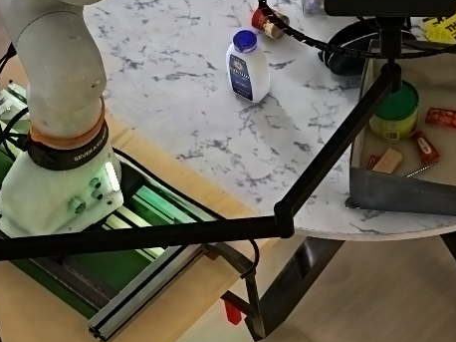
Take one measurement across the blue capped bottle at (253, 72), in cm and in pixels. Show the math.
True size ~ 7.2 cm
Opposite edges: (228, 72), (269, 72)
Size in the image = 269 - 228 = 41 px
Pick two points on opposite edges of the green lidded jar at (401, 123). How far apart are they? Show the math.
True size ~ 8.0 cm
Opposite edges: (373, 131), (419, 119)
Size in the image = sqrt((419 - 373)**2 + (131 - 119)**2) = 48 px
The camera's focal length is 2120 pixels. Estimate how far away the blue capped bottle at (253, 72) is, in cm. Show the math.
Distance from the camera = focal length * true size / size in the image = 2120 * 7.2 / 41 = 372.3 cm
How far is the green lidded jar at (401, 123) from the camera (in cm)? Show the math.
Distance from the camera = focal length * true size / size in the image = 2120 * 8.0 / 48 = 353.3 cm
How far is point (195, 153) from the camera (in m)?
3.579
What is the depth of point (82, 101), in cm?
308.0
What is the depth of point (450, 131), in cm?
358.9
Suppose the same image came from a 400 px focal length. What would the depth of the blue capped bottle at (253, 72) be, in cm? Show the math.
Distance from the camera = focal length * true size / size in the image = 400 * 7.2 / 41 = 70.2 cm
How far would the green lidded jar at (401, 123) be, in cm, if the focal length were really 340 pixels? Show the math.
Distance from the camera = focal length * true size / size in the image = 340 * 8.0 / 48 = 56.7 cm
